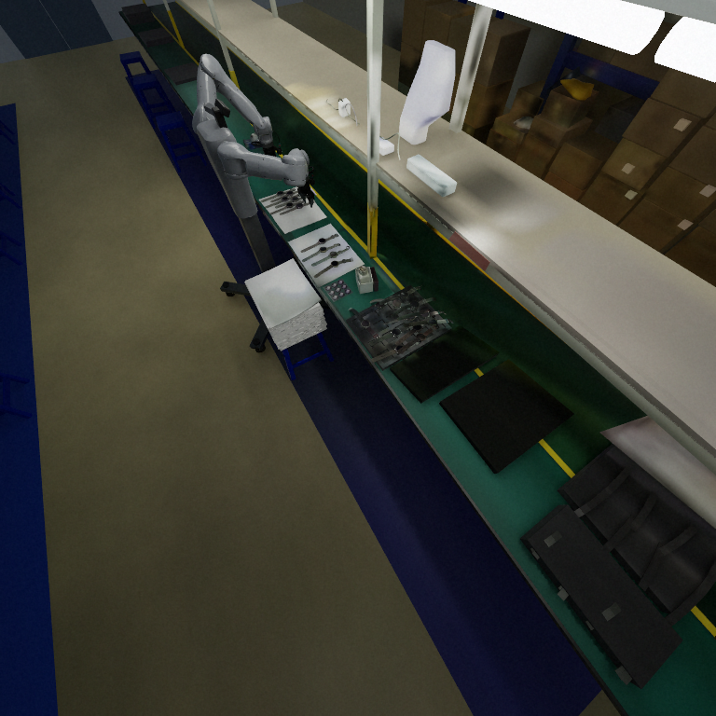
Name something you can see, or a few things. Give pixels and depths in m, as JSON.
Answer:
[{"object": "black tray", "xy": [445, 356], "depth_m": 1.328}, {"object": "long white block", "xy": [439, 183], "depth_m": 1.079}]

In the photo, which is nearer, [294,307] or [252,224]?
[294,307]

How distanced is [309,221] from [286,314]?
27.69 inches

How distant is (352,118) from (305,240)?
0.649 m

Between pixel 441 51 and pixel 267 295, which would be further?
pixel 267 295

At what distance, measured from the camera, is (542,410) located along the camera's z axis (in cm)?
118.9

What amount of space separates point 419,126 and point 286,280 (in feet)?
3.222

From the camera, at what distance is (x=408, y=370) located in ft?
4.264

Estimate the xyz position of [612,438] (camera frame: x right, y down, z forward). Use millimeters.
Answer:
(994, 316, 1122)

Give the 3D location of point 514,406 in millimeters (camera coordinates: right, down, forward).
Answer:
(656, 202, 1204)

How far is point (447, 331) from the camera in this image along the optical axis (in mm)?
1404

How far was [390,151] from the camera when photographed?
4.097 feet

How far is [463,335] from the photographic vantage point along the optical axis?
4.546ft

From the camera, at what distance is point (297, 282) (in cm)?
168.2

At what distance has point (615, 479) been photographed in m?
1.041

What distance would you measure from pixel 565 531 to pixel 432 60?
1718mm

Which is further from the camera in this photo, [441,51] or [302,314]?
[302,314]

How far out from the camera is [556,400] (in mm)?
1208
